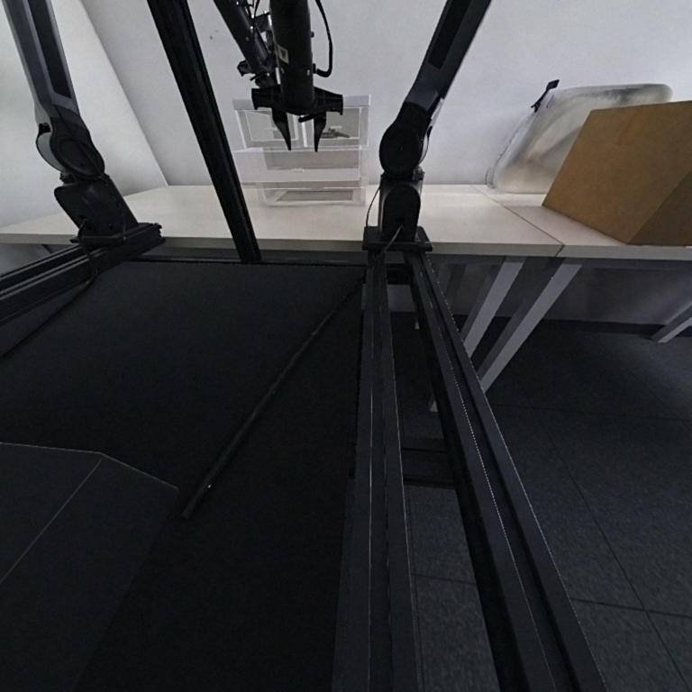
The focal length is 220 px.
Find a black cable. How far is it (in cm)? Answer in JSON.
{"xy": [248, 424], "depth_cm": 18.2}
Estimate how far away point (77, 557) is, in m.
0.097
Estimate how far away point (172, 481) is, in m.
0.158
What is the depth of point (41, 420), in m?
0.195
